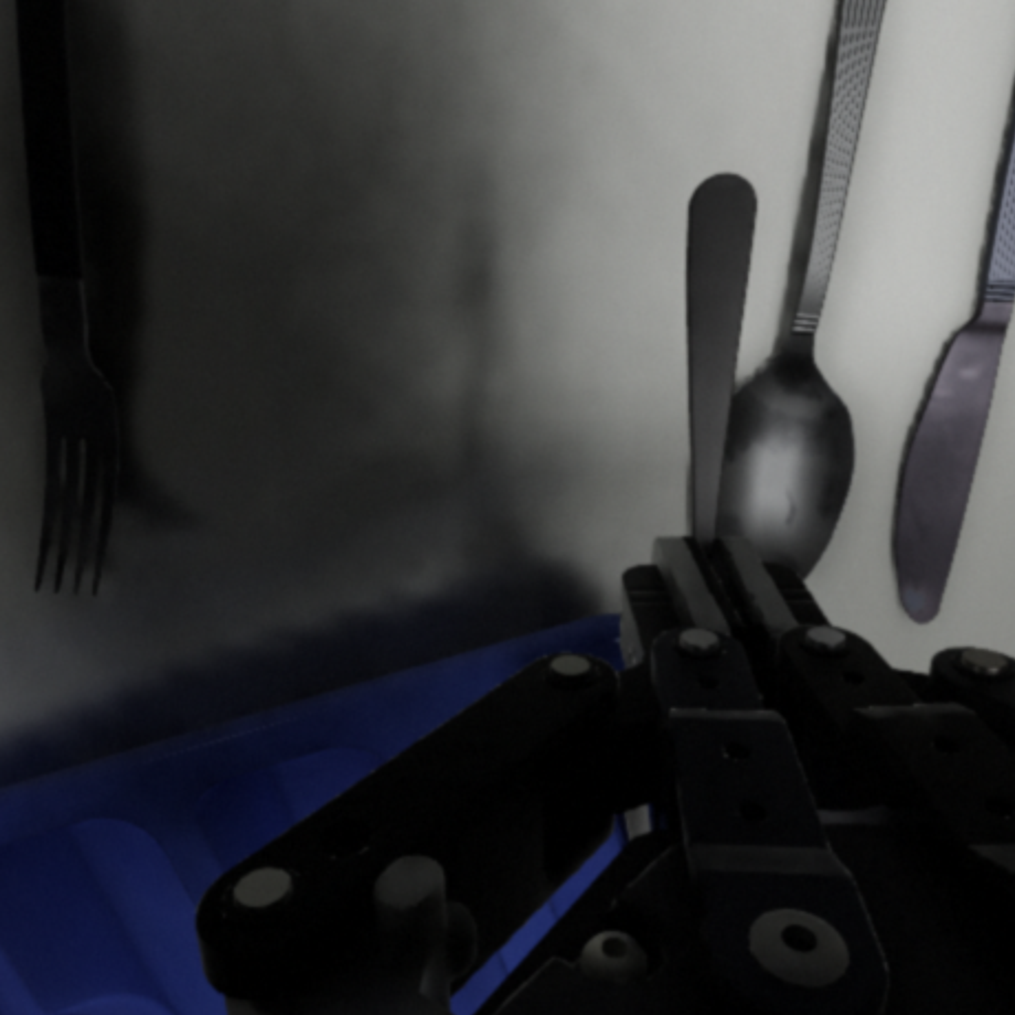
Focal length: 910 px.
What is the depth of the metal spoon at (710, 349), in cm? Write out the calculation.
True span ≈ 6.0 cm
Edges: (695, 538), (725, 172)
Apparent span = sqrt((725 - 695)^2 + (538 - 172)^2) = 367 px
Depth = focal length * true span / apparent span = 910 * 6.0 / 367 = 14.9 cm
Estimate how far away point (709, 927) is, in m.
0.068
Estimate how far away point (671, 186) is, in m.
0.233
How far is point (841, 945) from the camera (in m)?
0.065
